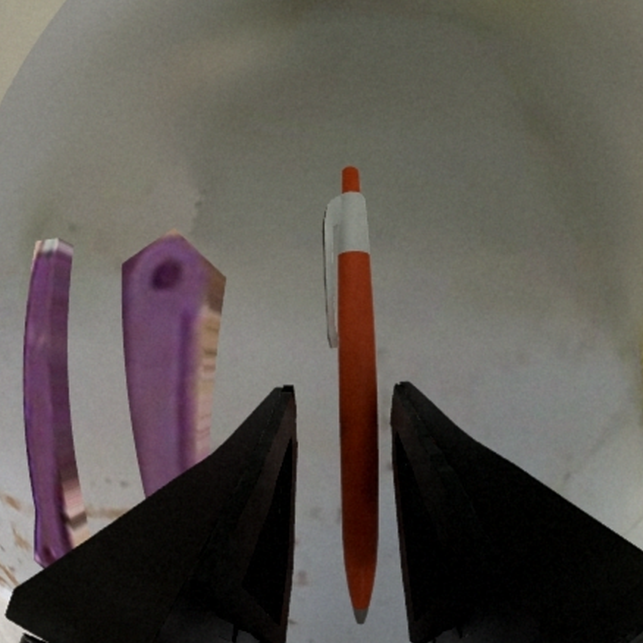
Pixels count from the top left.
Report the point-to-point distance between the purple tapered bar at pixel (50, 405) and the orange pen at pixel (364, 404). Report lengths in millimetres.
Answer: 104mm.
From this vantage point, how far off is pixel (56, 310), in millimetres?
Answer: 102mm.
Find the distance between the orange pen at pixel (364, 404) and the camera. Report lengths in millimetres.
Answer: 90mm.
How far is pixel (62, 333) located from pixel (56, 310), in millimetres?
Answer: 9mm.
How far is pixel (57, 444) to pixel (223, 507), in millimetres?
Answer: 93mm.
Which is farther out, the purple tapered bar at pixel (50, 405) or pixel (75, 631)?
Answer: The purple tapered bar at pixel (50, 405).
